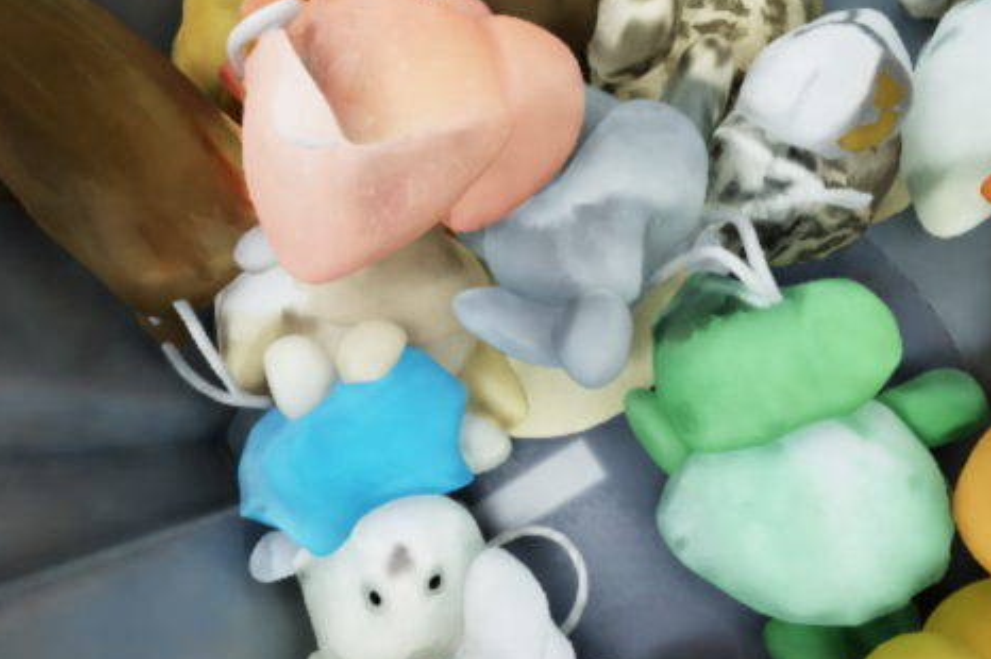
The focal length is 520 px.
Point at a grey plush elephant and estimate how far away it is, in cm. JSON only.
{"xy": [579, 234], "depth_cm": 8.0}
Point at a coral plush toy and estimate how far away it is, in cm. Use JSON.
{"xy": [373, 77], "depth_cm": 6.7}
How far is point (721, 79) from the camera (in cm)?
8.9
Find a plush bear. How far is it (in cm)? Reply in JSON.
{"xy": [330, 483], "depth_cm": 8.6}
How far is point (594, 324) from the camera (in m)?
0.081
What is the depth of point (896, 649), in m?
0.071
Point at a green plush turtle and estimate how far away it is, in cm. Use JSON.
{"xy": [828, 502], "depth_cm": 7.8}
